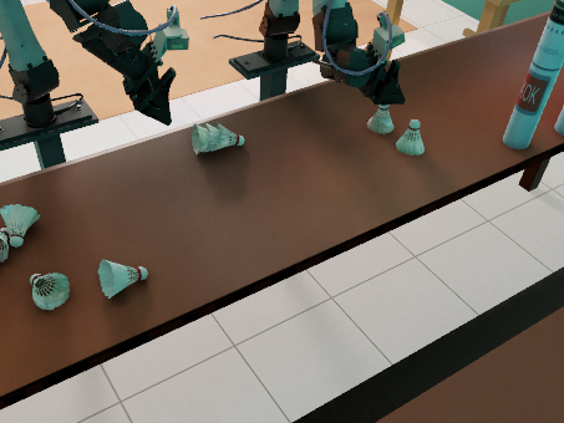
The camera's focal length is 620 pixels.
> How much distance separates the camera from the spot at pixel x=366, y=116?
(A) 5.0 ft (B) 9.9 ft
A
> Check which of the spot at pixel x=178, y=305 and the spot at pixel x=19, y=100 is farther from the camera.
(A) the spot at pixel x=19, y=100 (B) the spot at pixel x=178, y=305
A
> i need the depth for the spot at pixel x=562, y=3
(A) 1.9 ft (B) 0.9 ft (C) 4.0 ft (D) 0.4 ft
C
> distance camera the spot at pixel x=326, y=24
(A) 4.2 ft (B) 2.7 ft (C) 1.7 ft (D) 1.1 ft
A
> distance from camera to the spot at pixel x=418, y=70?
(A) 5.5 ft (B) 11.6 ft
A
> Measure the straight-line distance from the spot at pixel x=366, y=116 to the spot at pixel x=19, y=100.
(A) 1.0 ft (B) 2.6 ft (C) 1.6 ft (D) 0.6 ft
B
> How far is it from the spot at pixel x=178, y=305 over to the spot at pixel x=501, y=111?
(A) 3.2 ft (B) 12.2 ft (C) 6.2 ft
A
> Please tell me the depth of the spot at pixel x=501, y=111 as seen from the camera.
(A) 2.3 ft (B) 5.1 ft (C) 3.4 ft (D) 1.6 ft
B
